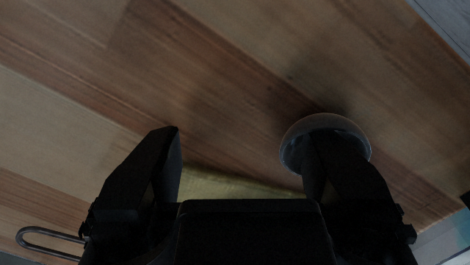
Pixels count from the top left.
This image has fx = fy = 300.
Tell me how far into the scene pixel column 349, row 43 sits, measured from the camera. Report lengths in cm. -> 11.5 centimetres
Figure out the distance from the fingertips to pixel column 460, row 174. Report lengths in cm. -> 11.6 centimetres
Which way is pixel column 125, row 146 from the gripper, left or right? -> left
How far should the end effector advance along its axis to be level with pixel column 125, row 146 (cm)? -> 1.1 centimetres
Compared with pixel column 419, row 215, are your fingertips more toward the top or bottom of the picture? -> top
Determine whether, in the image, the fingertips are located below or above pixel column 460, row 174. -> above
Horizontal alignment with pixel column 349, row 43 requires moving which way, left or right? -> right
